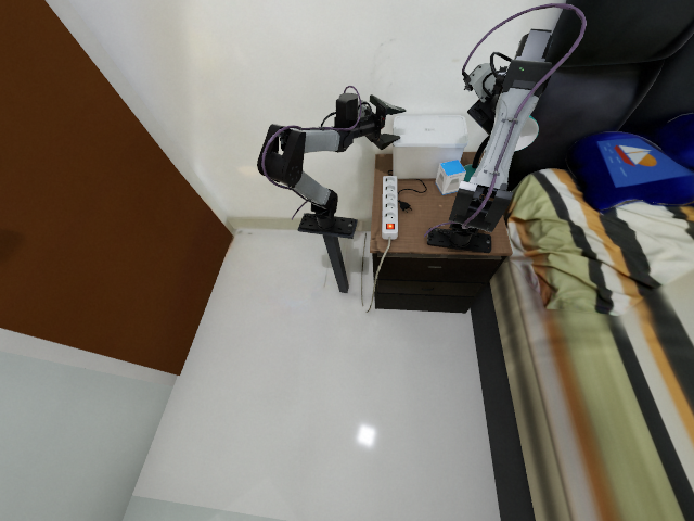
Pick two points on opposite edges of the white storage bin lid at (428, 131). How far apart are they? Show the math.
Actual span ≈ 25.8 cm
Endpoints: (392, 131), (467, 131)
Span in pixels = 467 - 392 = 75 px
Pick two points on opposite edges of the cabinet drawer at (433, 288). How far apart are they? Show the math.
Actual span ≈ 40.3 cm
Endpoints: (378, 287), (478, 290)
Span in pixels = √((478 - 378)² + (290 - 287)²) = 100 px
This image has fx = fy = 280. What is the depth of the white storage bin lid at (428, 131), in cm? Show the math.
Distance = focal length × actual span / span in pixels = 280 × 25.8 / 75 = 96.3 cm
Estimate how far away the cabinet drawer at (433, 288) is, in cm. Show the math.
Distance = focal length × actual span / span in pixels = 280 × 40.3 / 100 = 112.8 cm
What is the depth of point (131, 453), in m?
1.100
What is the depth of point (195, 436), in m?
1.191
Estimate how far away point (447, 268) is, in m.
0.985
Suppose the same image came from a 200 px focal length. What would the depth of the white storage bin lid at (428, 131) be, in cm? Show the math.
Distance = focal length × actual span / span in pixels = 200 × 25.8 / 75 = 68.8 cm
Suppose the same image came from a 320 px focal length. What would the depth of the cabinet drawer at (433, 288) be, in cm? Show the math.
Distance = focal length × actual span / span in pixels = 320 × 40.3 / 100 = 129.0 cm
